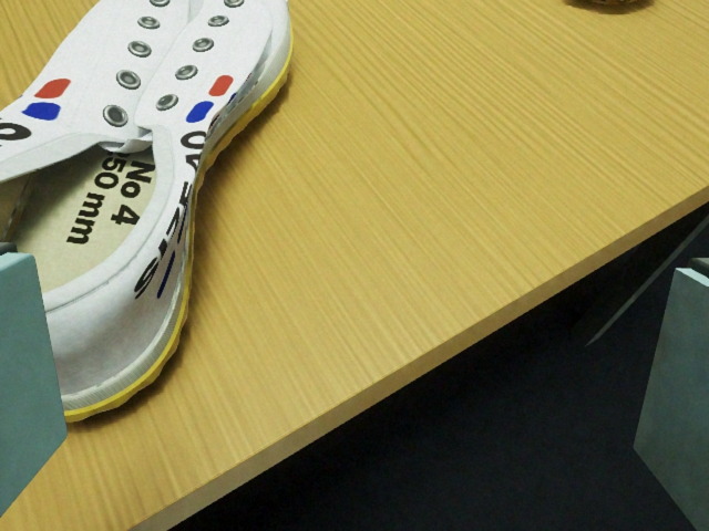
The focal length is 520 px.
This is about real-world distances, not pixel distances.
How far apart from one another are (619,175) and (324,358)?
0.151 meters

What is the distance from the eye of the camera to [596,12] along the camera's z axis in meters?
0.289

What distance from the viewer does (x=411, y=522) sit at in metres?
0.816

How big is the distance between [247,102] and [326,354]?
111 millimetres

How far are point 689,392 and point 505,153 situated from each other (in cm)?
18.0

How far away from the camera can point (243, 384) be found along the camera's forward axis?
0.171 metres

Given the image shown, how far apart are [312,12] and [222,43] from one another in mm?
99

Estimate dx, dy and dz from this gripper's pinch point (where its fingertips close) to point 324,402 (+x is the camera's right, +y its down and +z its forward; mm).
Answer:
(-9, 32, 96)

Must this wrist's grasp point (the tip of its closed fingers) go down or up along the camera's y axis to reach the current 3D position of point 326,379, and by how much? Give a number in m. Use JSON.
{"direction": "down", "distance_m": 0.025}

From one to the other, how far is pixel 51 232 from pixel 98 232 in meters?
0.016

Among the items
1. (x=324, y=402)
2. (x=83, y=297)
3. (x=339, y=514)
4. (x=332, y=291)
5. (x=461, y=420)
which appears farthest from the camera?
(x=461, y=420)

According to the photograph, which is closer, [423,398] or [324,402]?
[324,402]

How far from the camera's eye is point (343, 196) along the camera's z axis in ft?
0.705

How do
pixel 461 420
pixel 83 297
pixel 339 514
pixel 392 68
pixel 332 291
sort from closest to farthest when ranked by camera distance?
pixel 83 297, pixel 332 291, pixel 392 68, pixel 339 514, pixel 461 420

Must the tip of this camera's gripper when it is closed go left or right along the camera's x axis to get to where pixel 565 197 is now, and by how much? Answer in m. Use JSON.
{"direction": "right", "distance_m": 0.088}

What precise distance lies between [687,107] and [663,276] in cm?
95.8

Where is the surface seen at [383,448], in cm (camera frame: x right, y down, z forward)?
(5.0, 31.1, 87.7)

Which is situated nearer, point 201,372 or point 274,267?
point 201,372

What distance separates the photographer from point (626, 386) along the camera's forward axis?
0.941m

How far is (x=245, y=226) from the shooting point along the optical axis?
0.676ft

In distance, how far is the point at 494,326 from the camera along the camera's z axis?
0.666ft

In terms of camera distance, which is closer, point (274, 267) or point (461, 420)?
point (274, 267)

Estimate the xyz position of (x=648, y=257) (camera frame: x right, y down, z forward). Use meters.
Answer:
(0.427, -0.012, 0.752)

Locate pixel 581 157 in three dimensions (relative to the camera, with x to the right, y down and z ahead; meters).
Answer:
(0.100, -0.048, 0.228)

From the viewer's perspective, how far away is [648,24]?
284 mm

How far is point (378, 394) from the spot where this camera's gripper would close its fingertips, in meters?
0.118

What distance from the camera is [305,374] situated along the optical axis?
0.173m
